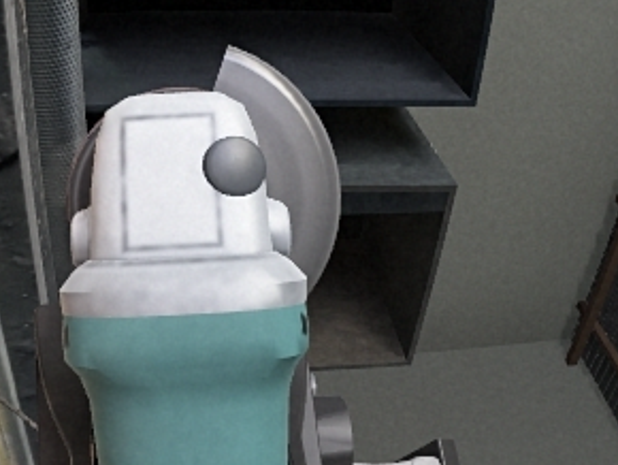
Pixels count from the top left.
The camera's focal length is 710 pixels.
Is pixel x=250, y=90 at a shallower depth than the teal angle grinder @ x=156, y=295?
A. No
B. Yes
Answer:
A. No
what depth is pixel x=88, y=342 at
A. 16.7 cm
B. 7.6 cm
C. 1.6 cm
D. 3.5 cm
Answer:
A. 16.7 cm
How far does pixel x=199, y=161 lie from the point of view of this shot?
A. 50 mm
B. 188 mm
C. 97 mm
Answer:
B. 188 mm
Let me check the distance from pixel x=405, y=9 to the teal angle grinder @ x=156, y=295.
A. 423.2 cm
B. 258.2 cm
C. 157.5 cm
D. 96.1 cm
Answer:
C. 157.5 cm
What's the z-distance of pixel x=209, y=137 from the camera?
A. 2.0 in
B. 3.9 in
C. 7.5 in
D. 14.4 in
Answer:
C. 7.5 in
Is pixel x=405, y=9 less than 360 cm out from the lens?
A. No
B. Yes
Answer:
B. Yes
